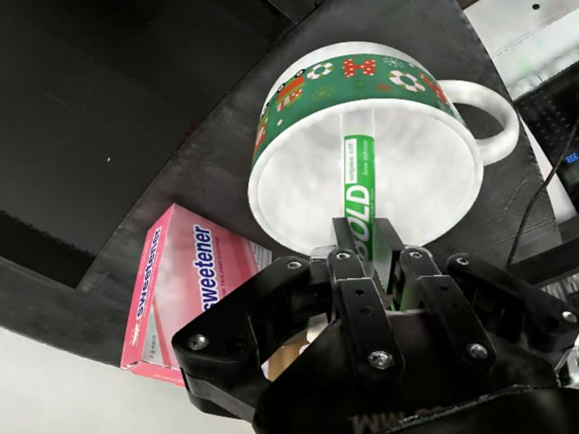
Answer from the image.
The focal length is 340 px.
**If you measured straight from the spot at pixel (x=127, y=401) to the spot at pixel (x=328, y=383) with a ruler, what would you get? Roughly is fine. Tell me briefly.**
They're about 59 centimetres apart.

**Am I right that the spot at pixel (x=567, y=188) is closer to the camera than the spot at pixel (x=173, y=67), or not?**
no

**Quick one: depth of the spot at pixel (x=33, y=262)? Roughly is fine. Tell me briefly.**
The spot at pixel (x=33, y=262) sits about 40 centimetres away.

**nearer the camera? the spot at pixel (x=187, y=363) or the spot at pixel (x=183, y=200)
Tell me briefly.**
The spot at pixel (x=187, y=363) is closer to the camera.

